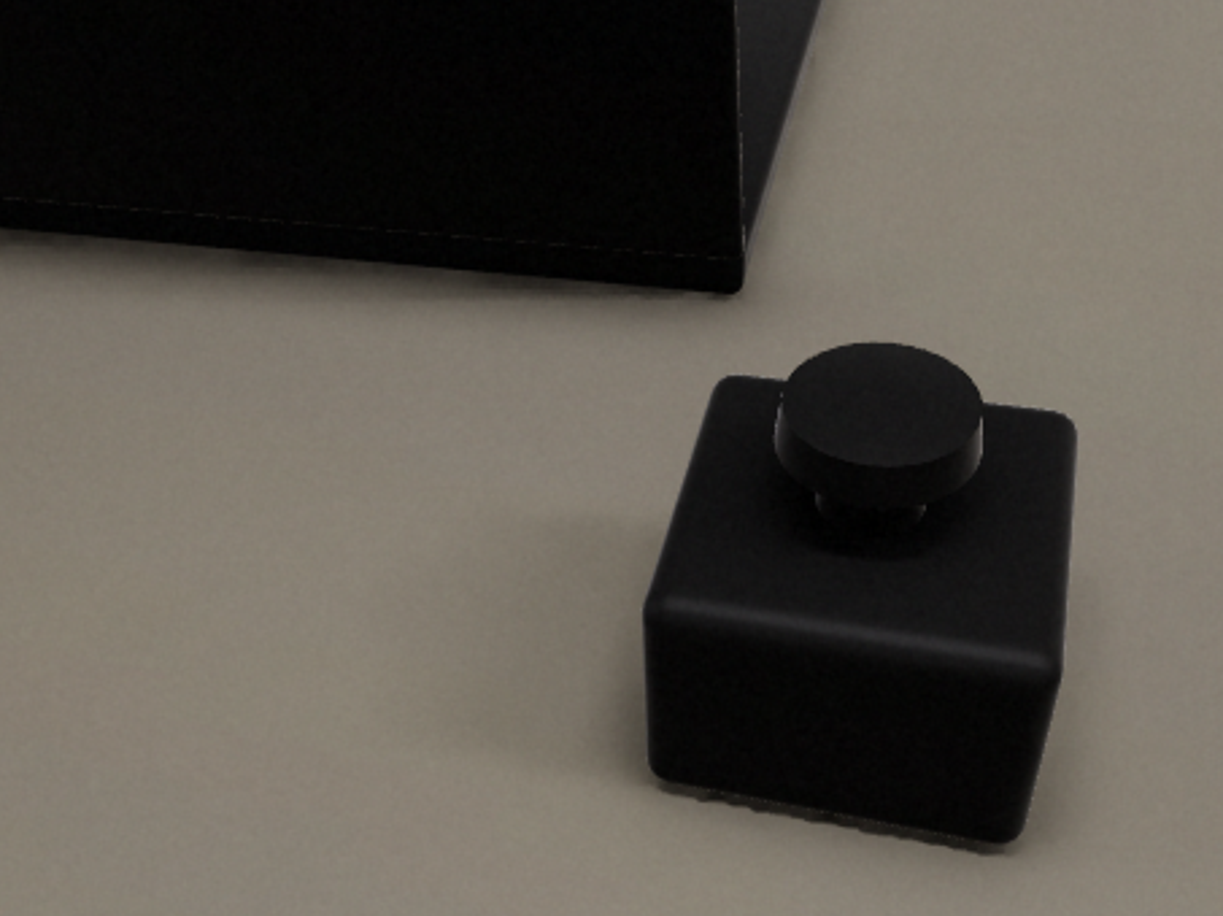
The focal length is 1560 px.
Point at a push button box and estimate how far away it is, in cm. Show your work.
Pixel: (822, 566)
Opposite edges: (820, 810), (909, 346)
Span in the image = √((909 − 820)² + (810 − 346)²) = 472 px
Real span ≈ 9.8 cm
Depth = focal length × real span ÷ span in the image = 1560 × 9.8 ÷ 472 = 32.4 cm
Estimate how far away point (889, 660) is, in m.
0.29
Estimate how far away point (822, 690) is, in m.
0.30
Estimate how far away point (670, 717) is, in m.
0.32
